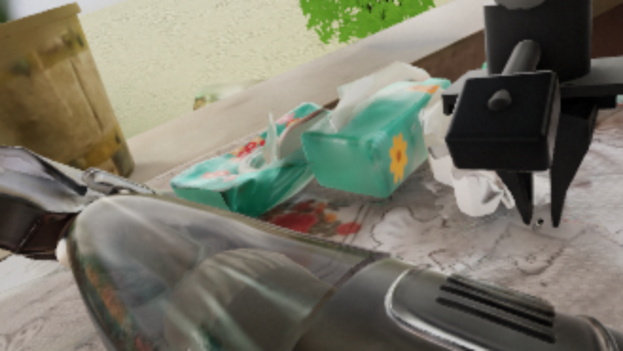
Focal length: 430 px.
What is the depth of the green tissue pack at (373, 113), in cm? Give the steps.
Actual size ≈ 12.1 cm
Edge pixels: (349, 191), (389, 66)
Size in pixels = √((389 − 349)² + (191 − 66)²) = 131 px
Depth = focal length × actual size ÷ size in pixels = 430 × 12.1 ÷ 131 = 39.7 cm
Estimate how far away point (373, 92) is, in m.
0.406
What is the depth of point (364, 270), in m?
0.151
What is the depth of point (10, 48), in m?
0.491
